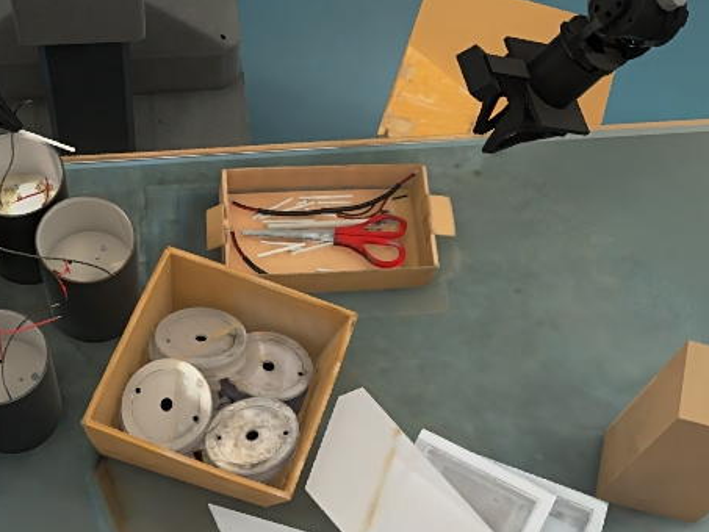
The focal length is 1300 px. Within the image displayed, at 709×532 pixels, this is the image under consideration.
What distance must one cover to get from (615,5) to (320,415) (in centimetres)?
45.1

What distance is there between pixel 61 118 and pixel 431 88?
1.777 ft

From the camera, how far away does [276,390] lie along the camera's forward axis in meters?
1.282

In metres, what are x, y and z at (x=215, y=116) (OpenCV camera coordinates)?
(-0.230, -0.246, 2.145)

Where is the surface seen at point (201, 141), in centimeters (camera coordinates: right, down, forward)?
(-25.0, -20.3, 212.1)

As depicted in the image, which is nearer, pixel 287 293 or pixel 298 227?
pixel 287 293

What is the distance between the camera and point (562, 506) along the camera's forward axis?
1.275 metres

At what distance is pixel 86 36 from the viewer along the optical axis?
171.0 centimetres

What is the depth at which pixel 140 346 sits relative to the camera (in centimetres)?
127.4

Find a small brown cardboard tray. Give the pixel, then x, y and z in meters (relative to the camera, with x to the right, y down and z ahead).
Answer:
(360, 274), at (0.007, 0.009, 1.372)

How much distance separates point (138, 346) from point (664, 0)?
1.922 feet

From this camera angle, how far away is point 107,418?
48.99 inches

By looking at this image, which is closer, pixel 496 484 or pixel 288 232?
pixel 496 484

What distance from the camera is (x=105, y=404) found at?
1.212 meters

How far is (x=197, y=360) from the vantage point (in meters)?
1.261

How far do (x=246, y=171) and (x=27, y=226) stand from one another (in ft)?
0.838

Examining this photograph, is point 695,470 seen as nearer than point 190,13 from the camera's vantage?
Yes

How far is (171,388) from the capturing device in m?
1.251
